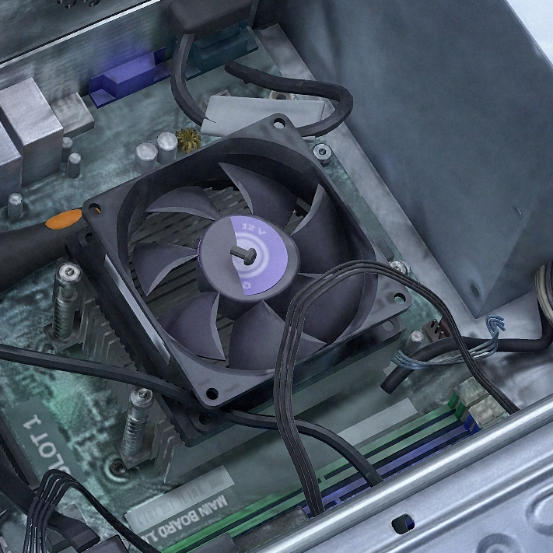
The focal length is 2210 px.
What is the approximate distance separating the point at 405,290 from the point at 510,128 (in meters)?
0.06

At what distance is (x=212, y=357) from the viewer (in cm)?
68.8

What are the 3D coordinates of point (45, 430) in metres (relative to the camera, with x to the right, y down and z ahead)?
(-0.078, 0.052, 0.742)

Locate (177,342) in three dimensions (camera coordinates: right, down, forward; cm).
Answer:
(-3.1, 2.1, 68.8)

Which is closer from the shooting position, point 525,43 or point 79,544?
point 79,544

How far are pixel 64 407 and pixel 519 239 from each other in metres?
0.16

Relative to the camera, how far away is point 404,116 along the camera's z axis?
2.544ft

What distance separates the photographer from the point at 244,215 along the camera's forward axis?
71.4cm

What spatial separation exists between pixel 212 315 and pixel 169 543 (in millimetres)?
86

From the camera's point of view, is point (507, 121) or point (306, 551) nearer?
point (306, 551)

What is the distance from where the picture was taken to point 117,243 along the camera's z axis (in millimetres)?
697

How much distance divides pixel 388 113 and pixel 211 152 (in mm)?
90

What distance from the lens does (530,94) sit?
2.256 feet

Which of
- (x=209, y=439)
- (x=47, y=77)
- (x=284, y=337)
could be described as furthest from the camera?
(x=47, y=77)

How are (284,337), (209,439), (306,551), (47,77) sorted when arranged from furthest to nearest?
(47,77), (209,439), (284,337), (306,551)

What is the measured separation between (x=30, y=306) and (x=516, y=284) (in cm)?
17.2

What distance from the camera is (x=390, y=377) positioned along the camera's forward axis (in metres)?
0.74

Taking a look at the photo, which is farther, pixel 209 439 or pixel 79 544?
pixel 209 439

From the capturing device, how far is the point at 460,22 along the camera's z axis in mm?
709

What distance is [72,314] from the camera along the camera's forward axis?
73.1 cm

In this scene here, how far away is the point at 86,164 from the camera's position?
2.591 ft

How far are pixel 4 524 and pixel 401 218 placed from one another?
191mm

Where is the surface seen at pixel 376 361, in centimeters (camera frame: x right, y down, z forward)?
(3.4, 2.9, 74.5)
